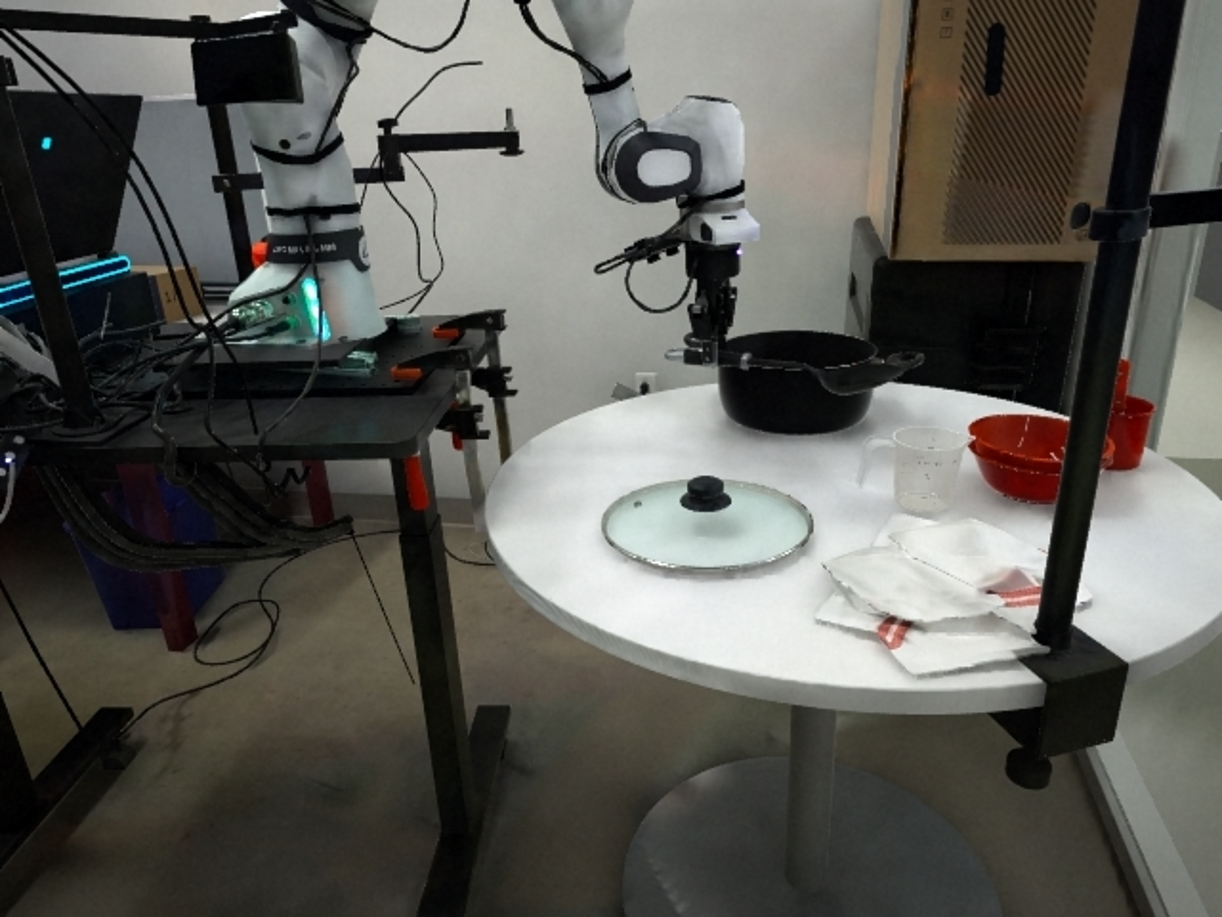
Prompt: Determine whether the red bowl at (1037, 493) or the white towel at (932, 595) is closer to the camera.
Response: The white towel.

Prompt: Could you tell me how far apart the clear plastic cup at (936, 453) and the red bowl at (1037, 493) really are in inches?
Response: 5.6 inches.

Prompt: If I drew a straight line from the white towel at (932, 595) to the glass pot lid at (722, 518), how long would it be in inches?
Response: 9.9 inches.

